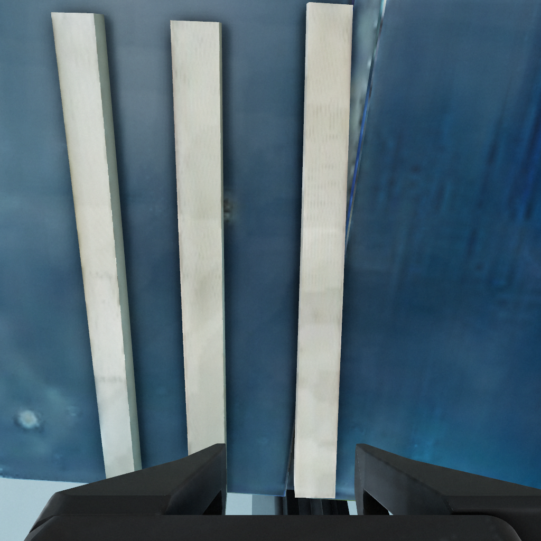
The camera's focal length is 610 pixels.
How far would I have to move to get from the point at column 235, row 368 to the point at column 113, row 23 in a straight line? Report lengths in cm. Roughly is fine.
~17 cm
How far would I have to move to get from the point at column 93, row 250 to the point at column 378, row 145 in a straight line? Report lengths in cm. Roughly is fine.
~13 cm
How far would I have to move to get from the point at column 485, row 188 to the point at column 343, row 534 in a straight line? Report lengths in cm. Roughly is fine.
~23 cm
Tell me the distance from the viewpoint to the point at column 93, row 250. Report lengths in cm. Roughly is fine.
~27 cm
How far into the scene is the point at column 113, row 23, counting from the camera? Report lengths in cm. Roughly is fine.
~25 cm
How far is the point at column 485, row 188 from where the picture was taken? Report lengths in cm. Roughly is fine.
~28 cm
